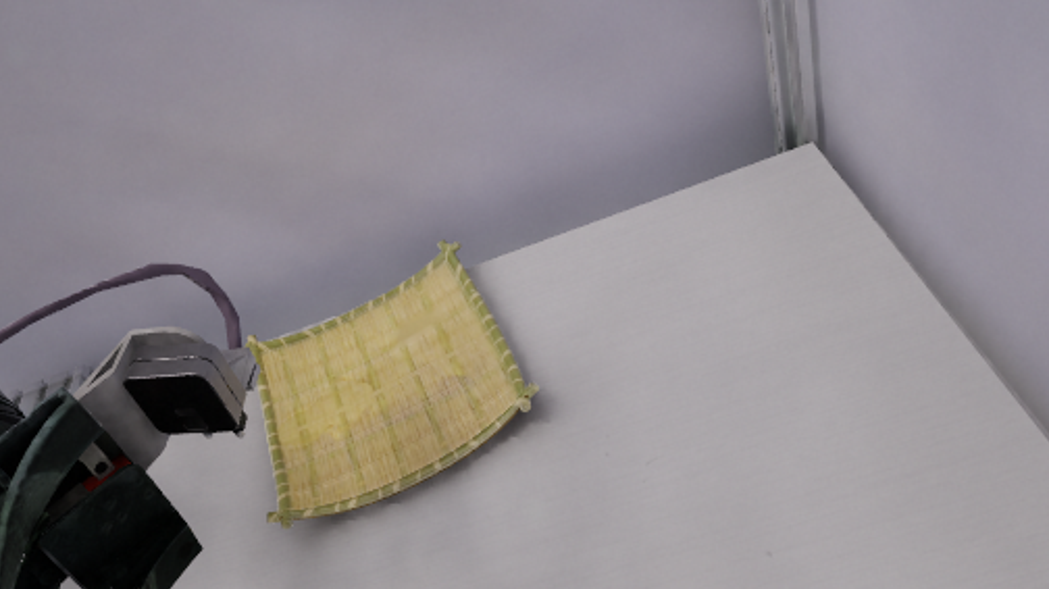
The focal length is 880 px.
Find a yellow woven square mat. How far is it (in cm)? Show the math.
Pixel: (384, 369)
Edge pixels: (268, 441), (499, 327)
Size in pixels = sqrt((499 - 268)^2 + (441 - 327)^2) = 258 px
True size: about 21.1 cm
Depth = focal length * true size / size in pixels = 880 * 21.1 / 258 = 72.0 cm
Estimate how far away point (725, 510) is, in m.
0.560
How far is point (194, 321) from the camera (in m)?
0.894
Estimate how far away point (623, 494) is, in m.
0.593
